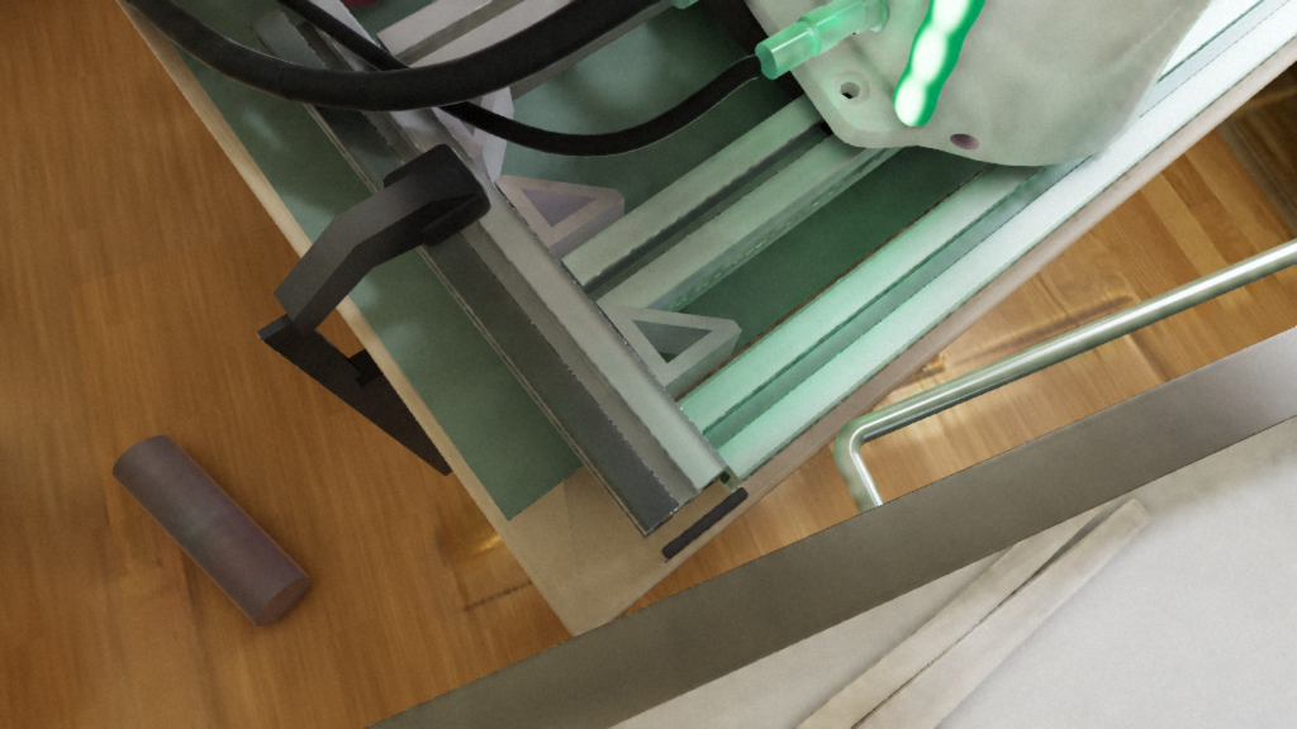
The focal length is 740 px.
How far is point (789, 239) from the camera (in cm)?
33.5
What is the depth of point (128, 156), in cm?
118.5
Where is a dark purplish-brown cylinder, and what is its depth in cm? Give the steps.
Position in the image: (179, 479)
Edges: (130, 447), (289, 608)
Size in pixels = √((289 - 130)² + (608 - 447)²) = 226 px
Physical size ≈ 29.4 cm
Depth = focal length · physical size / size in pixels = 740 · 29.4 / 226 = 96.3 cm
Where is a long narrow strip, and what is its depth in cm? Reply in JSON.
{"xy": [860, 696], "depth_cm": 30.5}
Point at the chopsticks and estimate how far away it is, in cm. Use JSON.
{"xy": [935, 701], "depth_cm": 30.4}
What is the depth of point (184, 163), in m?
1.18
